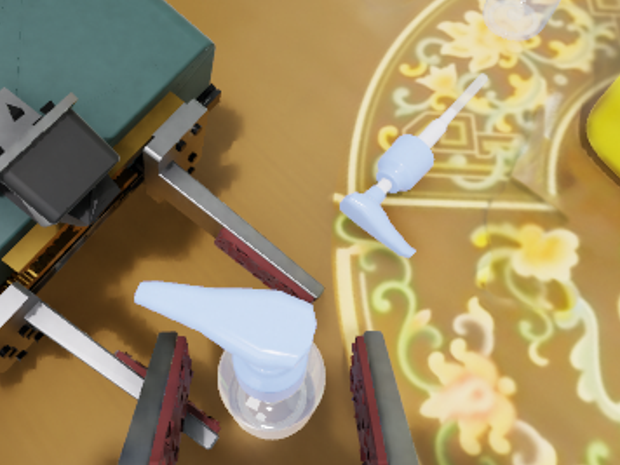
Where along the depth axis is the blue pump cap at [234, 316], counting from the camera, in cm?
10.0 centimeters
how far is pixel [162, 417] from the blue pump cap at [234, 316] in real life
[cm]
3.3 centimeters
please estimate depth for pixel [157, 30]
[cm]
16.6 centimeters
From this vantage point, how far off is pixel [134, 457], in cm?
9.9 centimeters
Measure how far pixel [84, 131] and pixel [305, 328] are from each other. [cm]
7.1 centimeters
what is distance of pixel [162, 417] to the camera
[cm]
10.9 centimeters
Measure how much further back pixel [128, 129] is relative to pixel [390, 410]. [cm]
4.3 centimeters
